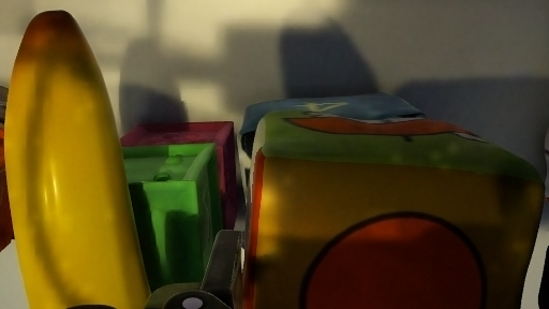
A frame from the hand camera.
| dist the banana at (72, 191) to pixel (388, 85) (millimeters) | 183 |
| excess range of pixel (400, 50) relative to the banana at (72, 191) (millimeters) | 125 |
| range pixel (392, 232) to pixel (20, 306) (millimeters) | 272 |
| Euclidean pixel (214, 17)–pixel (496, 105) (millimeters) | 157 |
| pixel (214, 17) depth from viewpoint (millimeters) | 280 |
